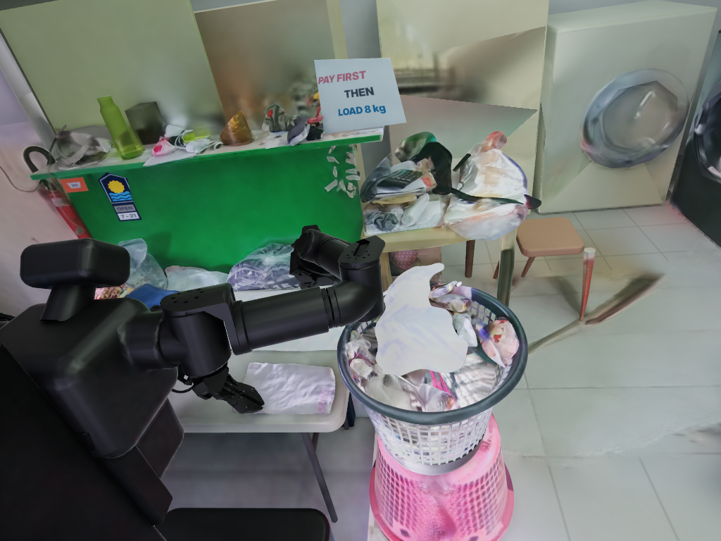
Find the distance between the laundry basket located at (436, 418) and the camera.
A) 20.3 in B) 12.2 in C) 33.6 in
C

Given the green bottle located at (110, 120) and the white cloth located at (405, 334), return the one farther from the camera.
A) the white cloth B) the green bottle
B

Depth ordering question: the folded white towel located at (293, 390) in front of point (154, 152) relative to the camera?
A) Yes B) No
A

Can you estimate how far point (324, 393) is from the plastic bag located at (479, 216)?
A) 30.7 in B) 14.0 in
A

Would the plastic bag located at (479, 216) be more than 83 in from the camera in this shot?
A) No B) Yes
A

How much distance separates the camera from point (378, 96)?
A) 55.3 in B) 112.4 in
A

